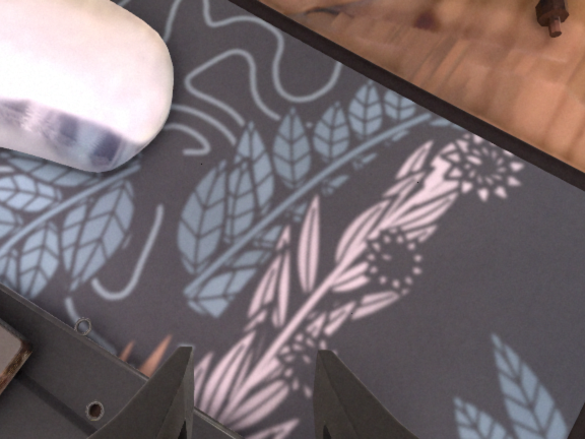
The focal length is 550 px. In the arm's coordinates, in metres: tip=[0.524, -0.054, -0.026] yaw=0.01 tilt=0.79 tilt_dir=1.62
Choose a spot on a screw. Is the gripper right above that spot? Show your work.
Screw: at (548, 13)
Spot straight below the gripper: (258, 380)
Error right in the image ≈ 0.105 m
Error up in the image ≈ 0.130 m
Image right, in the arm's axes = (cos(yaw), sin(yaw)) = (cos(0.01), sin(0.01)) = (1.000, 0.010)
Image up, in the arm's axes = (-sin(yaw), cos(yaw)) = (-0.010, 1.000)
Move = error right × image right + error up × image up = 0.105 × (1.000, 0.010) + 0.130 × (-0.010, 1.000) = (0.104, 0.131) m
Goal = tip + move = (0.524, -0.054) + (0.104, 0.131) = (0.628, 0.077) m
Distance to move = √(0.104² + 0.131²) = 0.167 m
Lined up (within 0.02 m)? 0.167 ≥ 0.02, so no
